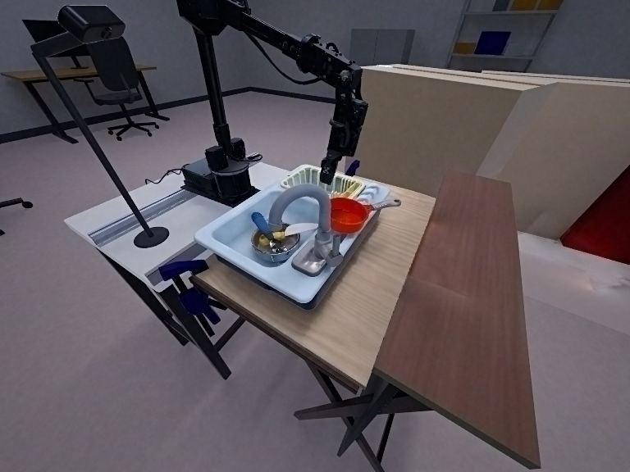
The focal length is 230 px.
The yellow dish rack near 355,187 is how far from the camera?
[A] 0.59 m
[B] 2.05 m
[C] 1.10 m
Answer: A
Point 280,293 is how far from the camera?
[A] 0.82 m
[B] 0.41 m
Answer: B
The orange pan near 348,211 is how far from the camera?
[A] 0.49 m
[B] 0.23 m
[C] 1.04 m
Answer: A
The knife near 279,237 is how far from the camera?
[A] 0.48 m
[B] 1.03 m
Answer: A
